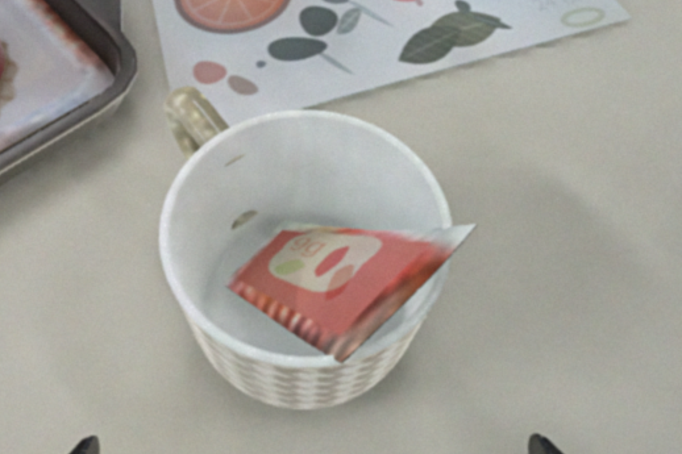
### What side-to-side motion aligns the claw with pixel (378, 250), in cm? No need to be exact.
2 cm to the right.

### What's the remaining forward stroke to the small red packet at (300, 279)?
A. 4 cm
B. 6 cm
B.

### In this wrist-cam shot, should you move up or down to point straight at pixel (378, 250)?
A. down
B. up
B.

### how far forward along the gripper's pointing direction is pixel (378, 250) relative to the finger tips
Measure in cm. No need to be exact.
5 cm.

